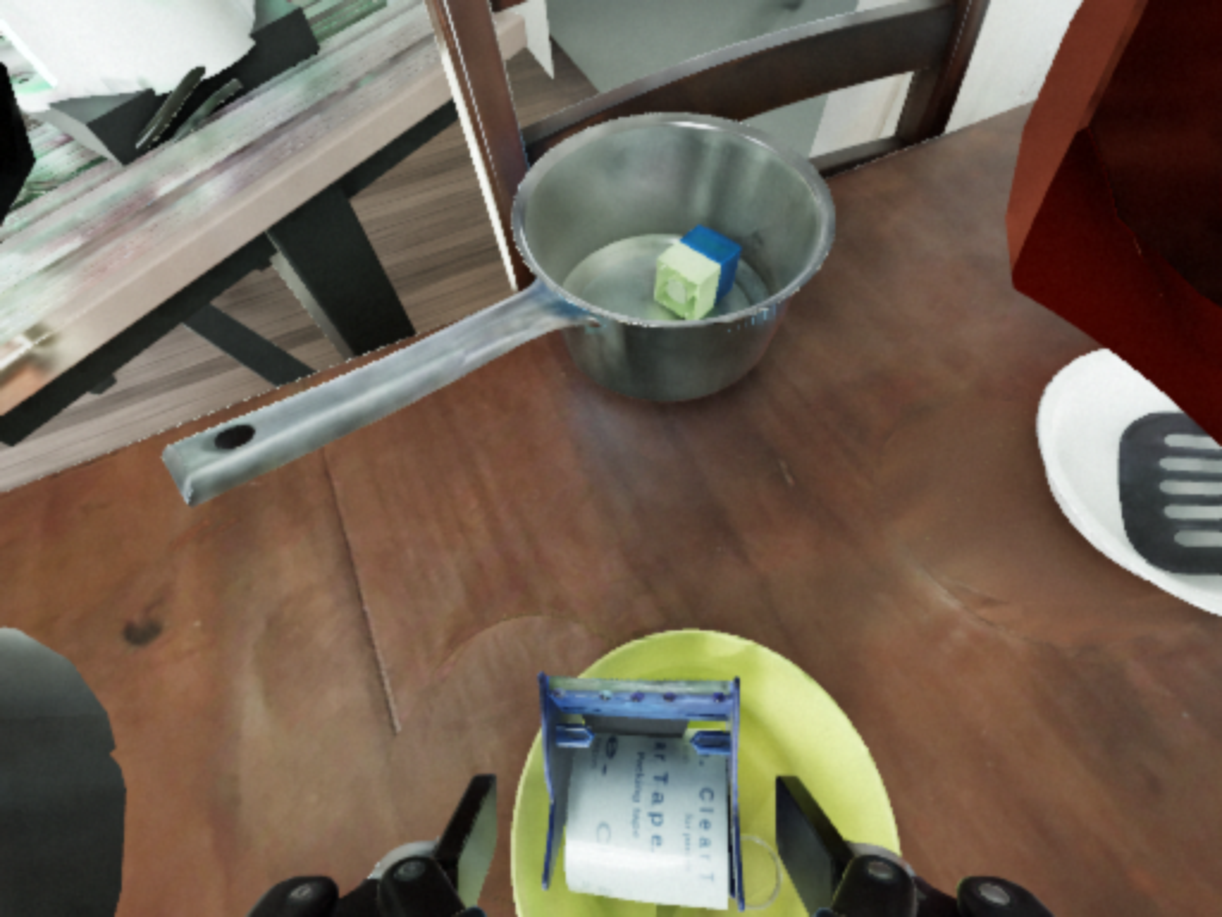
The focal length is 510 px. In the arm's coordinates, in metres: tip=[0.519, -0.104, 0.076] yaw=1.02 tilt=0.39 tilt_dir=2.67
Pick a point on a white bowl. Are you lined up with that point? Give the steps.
White bowl: at (1115, 395)
Going straight down, the gripper lands at: (632, 784)
Offset right in the picture: about 0.254 m
Offset up in the picture: about 0.167 m
Picture right, in the arm's axes = (cos(yaw), sin(yaw)) = (cos(1.02), sin(1.02)) = (0.523, 0.852)
Picture up, in the arm's axes = (-sin(yaw), cos(yaw)) = (-0.852, 0.523)
Move = offset right * picture right + offset up * picture up = 0.254 * (0.523, 0.852) + 0.167 * (-0.852, 0.523) = (-0.009, 0.304) m
Goal = tip + move = (0.519, -0.104) + (-0.009, 0.304) = (0.510, 0.200) m
Distance to move = sqrt((-0.009)^2 + 0.304^2) = 0.304 m
Lined up (within 0.02 m)? 0.304 >= 0.02, so no
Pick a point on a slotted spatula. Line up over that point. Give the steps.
Slotted spatula: at (1134, 440)
Going straight down, the gripper lands at: (632, 784)
Offset right in the picture: about 0.261 m
Offset up in the picture: about 0.145 m
Picture right, in the arm's axes = (cos(yaw), sin(yaw)) = (cos(1.02), sin(1.02)) = (0.523, 0.852)
Picture up, in the arm's axes = (-sin(yaw), cos(yaw)) = (-0.852, 0.523)
Move = offset right * picture right + offset up * picture up = 0.261 * (0.523, 0.852) + 0.145 * (-0.852, 0.523) = (0.013, 0.298) m
Goal = tip + move = (0.519, -0.104) + (0.013, 0.298) = (0.532, 0.194) m
Distance to move = sqrt(0.013^2 + 0.298^2) = 0.298 m
Already lined up (within 0.02 m)? 0.298 >= 0.02, so no
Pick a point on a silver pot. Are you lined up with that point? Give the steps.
Silver pot: at (683, 173)
Going straight down, the gripper lands at: (632, 784)
Offset right in the picture: about 0.037 m
Offset up in the picture: about 0.305 m
Picture right, in the arm's axes = (cos(yaw), sin(yaw)) = (cos(1.02), sin(1.02)) = (0.523, 0.852)
Picture up, in the arm's axes = (-sin(yaw), cos(yaw)) = (-0.852, 0.523)
Move = offset right * picture right + offset up * picture up = 0.037 * (0.523, 0.852) + 0.305 * (-0.852, 0.523) = (-0.241, 0.191) m
Goal = tip + move = (0.519, -0.104) + (-0.241, 0.191) = (0.278, 0.087) m
Distance to move = sqrt((-0.241)^2 + 0.191^2) = 0.308 m
Lined up (within 0.02 m)? 0.308 >= 0.02, so no
